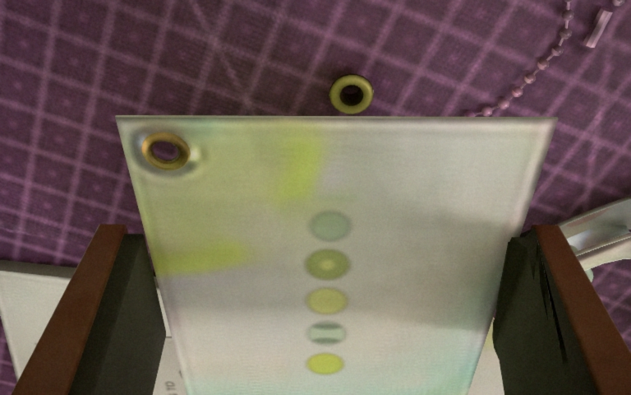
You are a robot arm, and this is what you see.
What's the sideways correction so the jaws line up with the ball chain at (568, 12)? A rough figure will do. That's 5 cm to the right.
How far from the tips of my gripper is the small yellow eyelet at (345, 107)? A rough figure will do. Around 4 cm, I'd say.
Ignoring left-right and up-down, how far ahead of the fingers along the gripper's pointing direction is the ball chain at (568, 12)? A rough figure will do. 4 cm.
